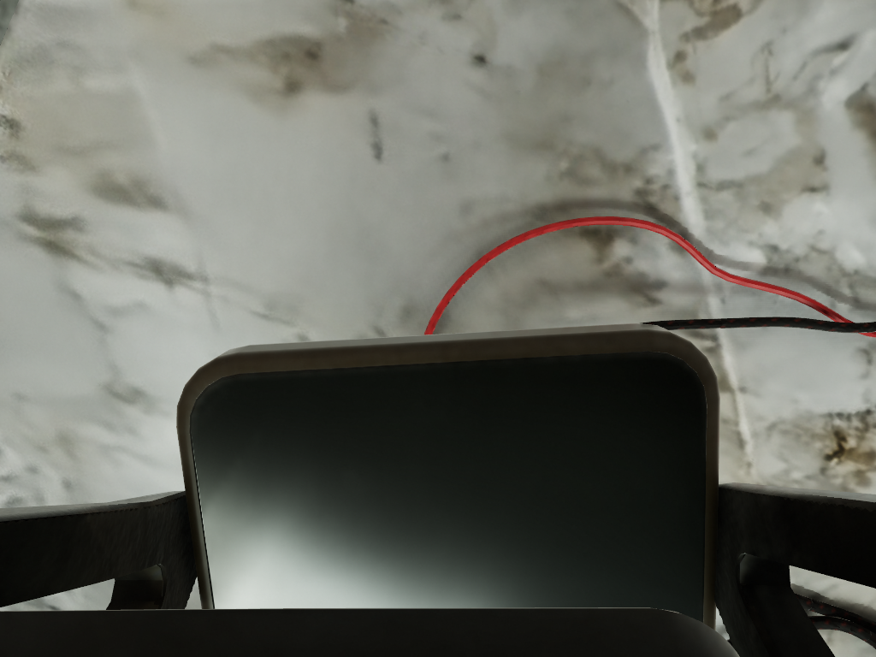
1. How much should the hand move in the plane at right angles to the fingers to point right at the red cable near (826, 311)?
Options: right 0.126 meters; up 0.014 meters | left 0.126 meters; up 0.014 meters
right 0.126 meters; up 0.014 meters
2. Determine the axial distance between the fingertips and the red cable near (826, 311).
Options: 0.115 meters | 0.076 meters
0.115 meters
